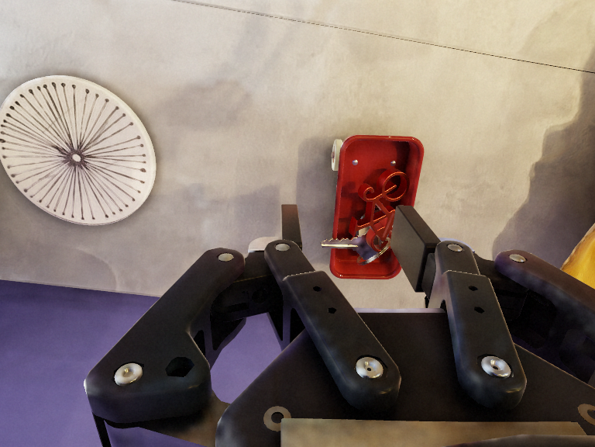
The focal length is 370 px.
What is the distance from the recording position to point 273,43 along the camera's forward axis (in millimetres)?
232

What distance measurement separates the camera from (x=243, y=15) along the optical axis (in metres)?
0.225

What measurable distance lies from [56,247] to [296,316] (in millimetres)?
270

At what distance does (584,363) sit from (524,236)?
0.711ft

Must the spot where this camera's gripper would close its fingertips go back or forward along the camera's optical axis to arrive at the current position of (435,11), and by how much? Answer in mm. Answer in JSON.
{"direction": "forward", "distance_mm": 55}

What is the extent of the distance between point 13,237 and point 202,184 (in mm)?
157

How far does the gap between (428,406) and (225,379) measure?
0.242 metres

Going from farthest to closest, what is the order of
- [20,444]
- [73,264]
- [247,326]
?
[247,326]
[73,264]
[20,444]

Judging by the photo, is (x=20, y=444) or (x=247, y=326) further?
(x=247, y=326)

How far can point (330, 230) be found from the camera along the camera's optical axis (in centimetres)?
29.2

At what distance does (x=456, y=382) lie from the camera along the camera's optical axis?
7.9 cm

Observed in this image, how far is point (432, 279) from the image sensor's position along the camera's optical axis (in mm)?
130

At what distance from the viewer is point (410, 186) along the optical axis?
0.769 ft

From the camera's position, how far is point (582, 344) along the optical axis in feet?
0.365

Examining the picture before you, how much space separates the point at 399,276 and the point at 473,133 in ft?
0.408

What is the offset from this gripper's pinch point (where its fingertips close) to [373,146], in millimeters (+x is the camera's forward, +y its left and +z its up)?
(64, -26, 48)

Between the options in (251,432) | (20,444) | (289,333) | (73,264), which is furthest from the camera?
(73,264)

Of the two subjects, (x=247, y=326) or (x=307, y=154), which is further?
(x=247, y=326)

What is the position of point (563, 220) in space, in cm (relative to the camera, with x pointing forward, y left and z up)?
(29.2, -20.7, 0.3)

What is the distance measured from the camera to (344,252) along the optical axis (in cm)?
27.0

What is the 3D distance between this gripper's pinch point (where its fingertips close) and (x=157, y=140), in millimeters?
157

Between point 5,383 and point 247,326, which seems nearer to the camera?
point 5,383

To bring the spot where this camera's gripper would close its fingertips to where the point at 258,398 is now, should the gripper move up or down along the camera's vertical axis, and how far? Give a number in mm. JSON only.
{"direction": "down", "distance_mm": 35}

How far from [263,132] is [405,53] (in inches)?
4.08

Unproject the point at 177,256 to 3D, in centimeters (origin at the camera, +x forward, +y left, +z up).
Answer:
(29.9, 9.7, -2.6)

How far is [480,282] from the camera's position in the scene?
0.329ft

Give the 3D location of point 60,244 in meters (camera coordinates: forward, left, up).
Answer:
(0.292, 0.187, -0.017)
